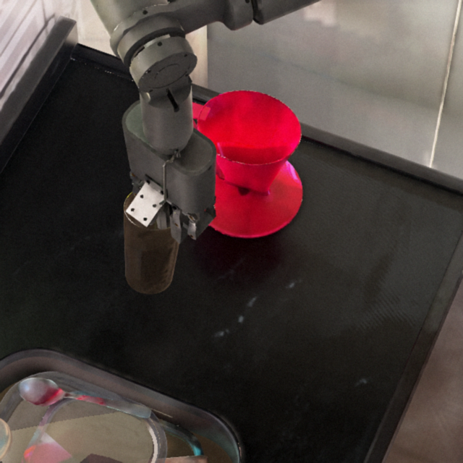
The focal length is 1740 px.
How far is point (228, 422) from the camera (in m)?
1.88
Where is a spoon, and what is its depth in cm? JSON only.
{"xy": [43, 387], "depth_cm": 194.3}
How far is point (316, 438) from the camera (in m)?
1.87
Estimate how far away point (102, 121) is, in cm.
209.1
